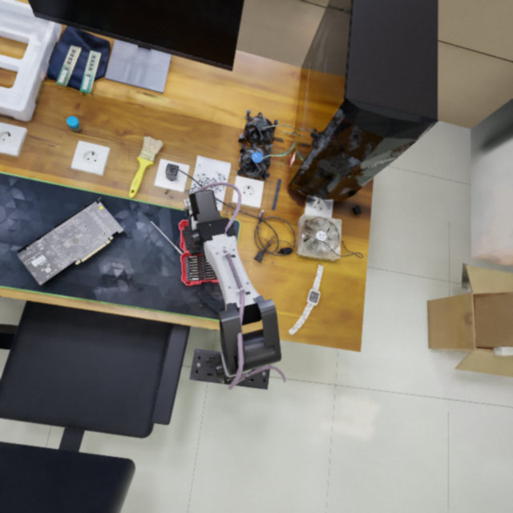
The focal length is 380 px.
(1) Would a ruler show the clear fan at pixel (321, 251) as wider than 20 cm?
Solution: No.
(2) Depth-wise, which is further back, the blue cloth bag or the graphics card at pixel (38, 260)? Answer in a sentence.
Solution: It's the blue cloth bag.
(3) Tell me how far it is between the graphics card at pixel (38, 260) and the clear fan at pixel (321, 251). Roughly is fine. Tell me briefly.
Solution: Straight line: 75 cm.
(4) In this picture, how far from the camera is the black pc case at pixel (364, 46)? Roughly is fine. Tell me briefly.
Solution: 76 cm, roughly.
